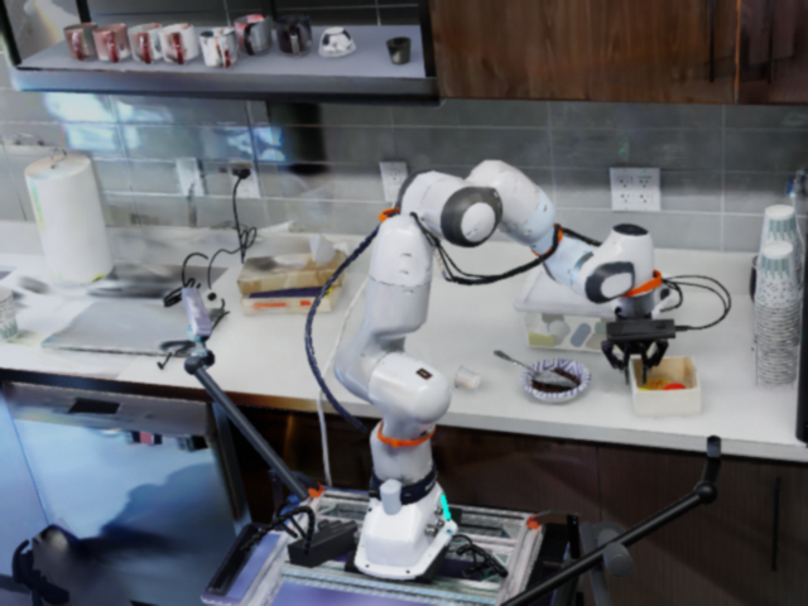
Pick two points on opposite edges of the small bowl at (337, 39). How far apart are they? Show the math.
Real size ~ 7.4 cm
Edge pixels: (320, 42), (353, 42)
Size in pixels = 353 - 320 = 33 px
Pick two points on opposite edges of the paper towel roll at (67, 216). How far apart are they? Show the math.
Real size ~ 17.9 cm
Edge pixels: (37, 224), (100, 208)
Size in pixels = sqrt((100 - 37)**2 + (224 - 208)**2) = 65 px
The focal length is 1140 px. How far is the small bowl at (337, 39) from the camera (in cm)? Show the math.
Depth = focal length * real size / size in pixels = 1140 * 7.4 / 33 = 255.6 cm
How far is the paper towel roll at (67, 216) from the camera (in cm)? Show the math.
Depth = focal length * real size / size in pixels = 1140 * 17.9 / 65 = 313.9 cm
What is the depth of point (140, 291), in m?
3.184
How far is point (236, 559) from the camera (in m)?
2.221
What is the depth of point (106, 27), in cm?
276.0
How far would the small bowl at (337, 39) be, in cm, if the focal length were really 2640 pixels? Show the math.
Depth = focal length * real size / size in pixels = 2640 * 7.4 / 33 = 592.0 cm
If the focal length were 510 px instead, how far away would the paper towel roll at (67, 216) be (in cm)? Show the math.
Depth = focal length * real size / size in pixels = 510 * 17.9 / 65 = 140.4 cm
